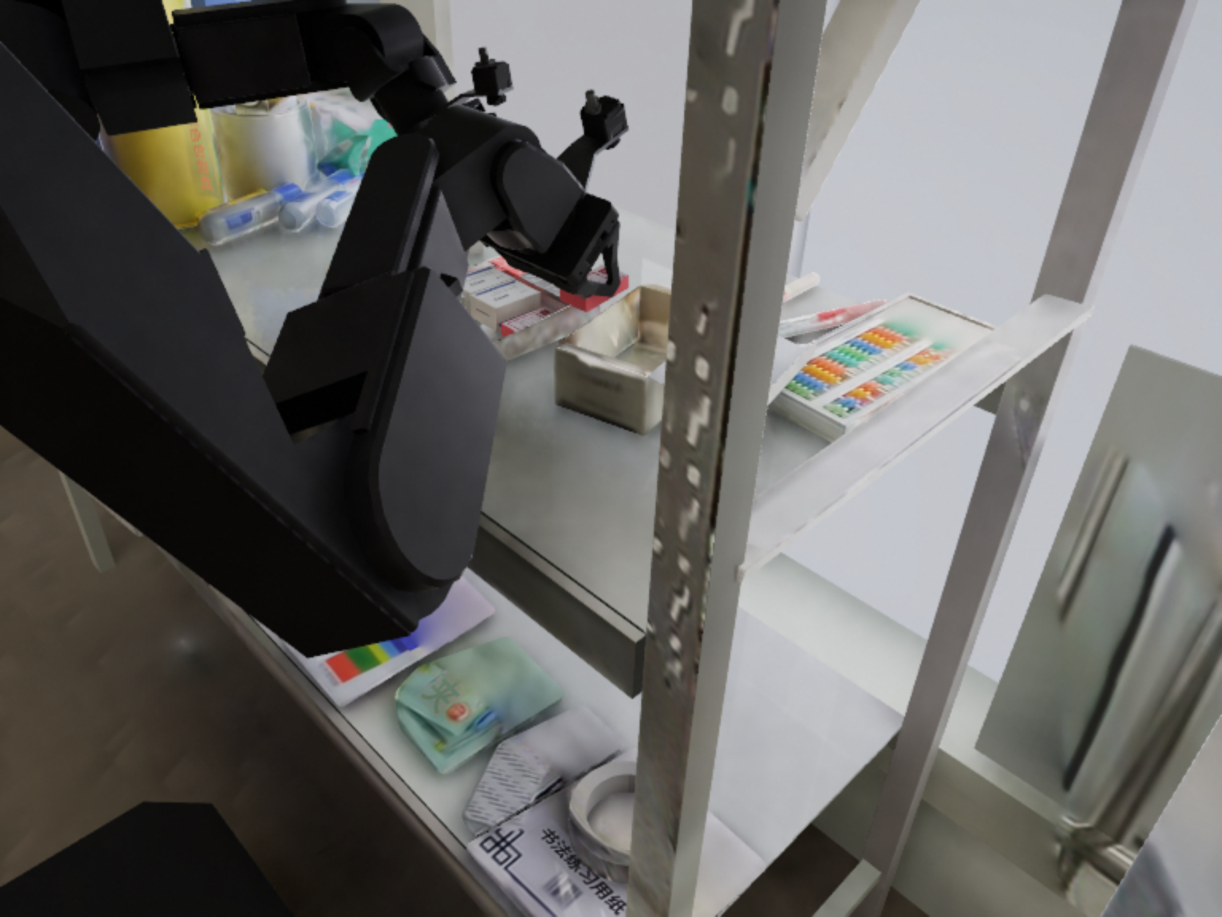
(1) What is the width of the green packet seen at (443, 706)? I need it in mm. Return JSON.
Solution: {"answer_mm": 174}
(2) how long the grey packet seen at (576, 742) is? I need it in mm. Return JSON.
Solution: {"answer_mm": 182}
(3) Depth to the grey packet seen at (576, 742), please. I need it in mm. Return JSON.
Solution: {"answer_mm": 1078}
